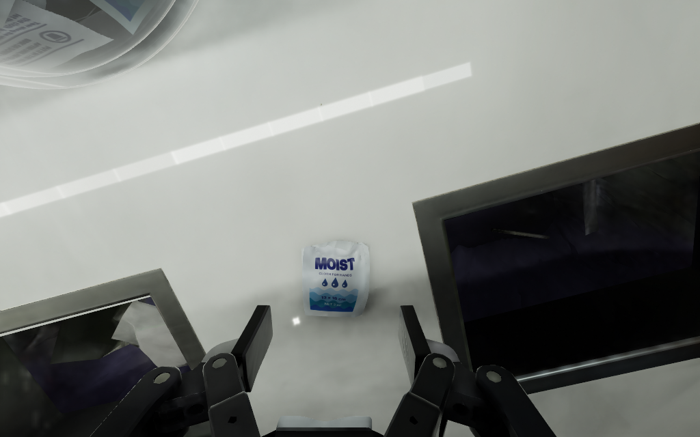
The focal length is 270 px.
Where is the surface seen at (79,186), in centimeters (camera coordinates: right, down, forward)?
(-17.4, -2.1, 17.6)

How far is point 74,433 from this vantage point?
0.30m

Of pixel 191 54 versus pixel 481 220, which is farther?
pixel 481 220

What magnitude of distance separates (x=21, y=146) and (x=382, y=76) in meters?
0.23

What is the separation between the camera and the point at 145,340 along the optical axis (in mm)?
382

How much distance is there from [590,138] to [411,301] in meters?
0.15

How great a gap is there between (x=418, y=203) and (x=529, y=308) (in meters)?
0.21

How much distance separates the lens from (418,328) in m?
0.13

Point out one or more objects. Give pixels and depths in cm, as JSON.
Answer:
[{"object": "white sachet", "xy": [337, 265], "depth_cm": 18.6}]

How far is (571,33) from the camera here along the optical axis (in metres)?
0.15

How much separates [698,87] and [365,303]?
241 millimetres

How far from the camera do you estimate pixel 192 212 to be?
0.595 ft

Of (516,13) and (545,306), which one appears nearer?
(516,13)

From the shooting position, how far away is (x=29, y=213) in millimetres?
181

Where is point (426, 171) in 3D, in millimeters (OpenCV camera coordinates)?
(49, -30, 174)

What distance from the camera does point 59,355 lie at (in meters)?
0.35

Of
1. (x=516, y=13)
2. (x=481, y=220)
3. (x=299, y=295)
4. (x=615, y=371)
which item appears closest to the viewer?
(x=516, y=13)

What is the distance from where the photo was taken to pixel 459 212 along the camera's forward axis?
181mm
